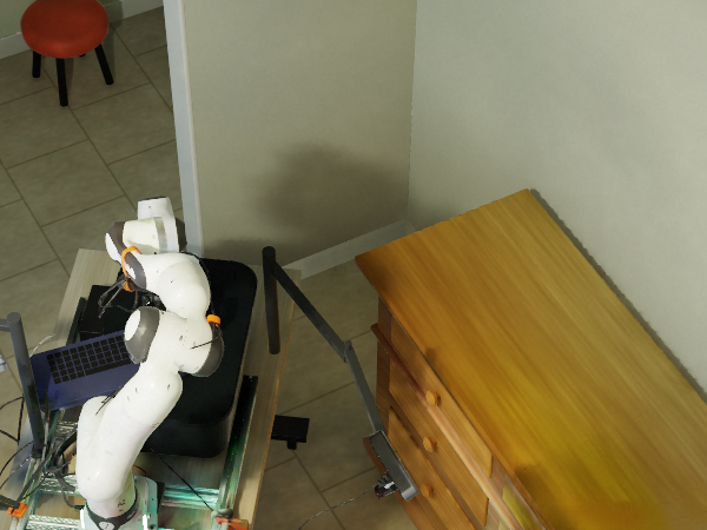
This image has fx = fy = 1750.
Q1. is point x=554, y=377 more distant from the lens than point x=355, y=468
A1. Nope.

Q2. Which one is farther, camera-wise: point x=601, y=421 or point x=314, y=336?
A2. Point x=314, y=336.

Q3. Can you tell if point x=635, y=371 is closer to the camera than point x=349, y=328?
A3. Yep.

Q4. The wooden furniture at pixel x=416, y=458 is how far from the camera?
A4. 4.83 m.

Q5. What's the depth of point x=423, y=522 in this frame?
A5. 4.95 m.

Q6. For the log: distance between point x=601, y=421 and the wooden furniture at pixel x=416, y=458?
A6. 0.76 m.

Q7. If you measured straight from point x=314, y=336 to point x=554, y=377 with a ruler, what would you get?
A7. 1.35 m.

